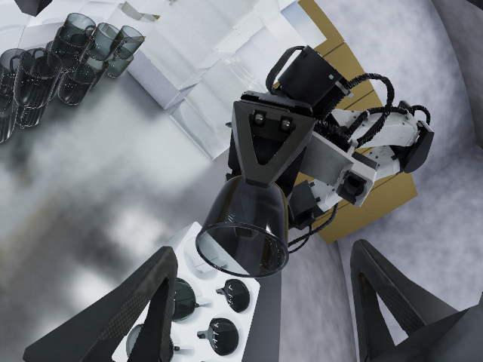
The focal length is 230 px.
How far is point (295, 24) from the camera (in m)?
0.509
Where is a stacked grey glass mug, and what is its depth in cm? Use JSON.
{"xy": [33, 89], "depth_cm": 14.8}
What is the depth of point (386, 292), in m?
0.063
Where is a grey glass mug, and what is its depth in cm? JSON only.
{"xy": [218, 243], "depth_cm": 15.4}
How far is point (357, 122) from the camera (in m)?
0.291
